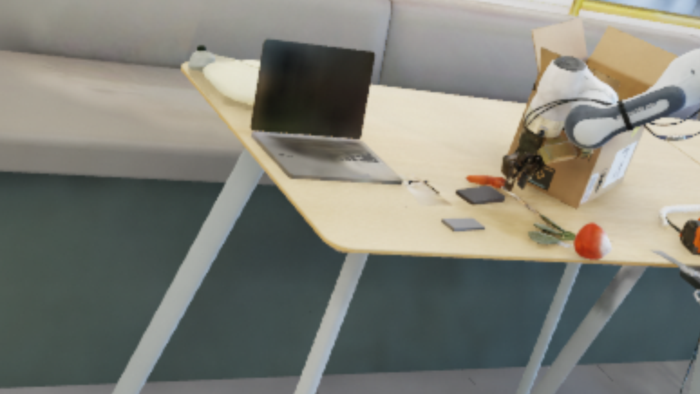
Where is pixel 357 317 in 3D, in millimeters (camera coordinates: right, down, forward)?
(22, 372, 4109)

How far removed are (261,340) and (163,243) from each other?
0.514 m

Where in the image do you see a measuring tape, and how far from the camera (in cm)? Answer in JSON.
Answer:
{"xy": [697, 241], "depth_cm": 305.6}

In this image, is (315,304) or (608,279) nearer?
(315,304)

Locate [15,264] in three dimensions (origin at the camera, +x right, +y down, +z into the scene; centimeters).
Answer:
(-86.2, 17.5, 345.3)

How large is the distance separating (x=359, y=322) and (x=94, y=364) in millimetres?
842

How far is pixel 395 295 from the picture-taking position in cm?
414.0

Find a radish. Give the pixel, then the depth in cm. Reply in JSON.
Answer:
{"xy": [595, 237], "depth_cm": 281.3}

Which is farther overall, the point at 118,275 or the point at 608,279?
the point at 608,279

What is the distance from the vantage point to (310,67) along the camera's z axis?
2.958 m

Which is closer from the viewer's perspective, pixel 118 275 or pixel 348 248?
pixel 348 248

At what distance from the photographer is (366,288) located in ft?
13.344

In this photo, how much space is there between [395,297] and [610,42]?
1.179m

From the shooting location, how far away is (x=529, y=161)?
2.996m

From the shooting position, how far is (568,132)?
2.818 meters

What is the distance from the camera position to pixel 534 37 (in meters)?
3.077

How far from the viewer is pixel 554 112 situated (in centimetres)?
289.1

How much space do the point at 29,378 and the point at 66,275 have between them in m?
0.330

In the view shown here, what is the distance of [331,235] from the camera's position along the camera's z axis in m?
2.573

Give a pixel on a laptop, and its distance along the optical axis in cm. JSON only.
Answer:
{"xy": [337, 100], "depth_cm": 301.5}

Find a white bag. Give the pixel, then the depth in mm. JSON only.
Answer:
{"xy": [243, 82], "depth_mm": 3081}
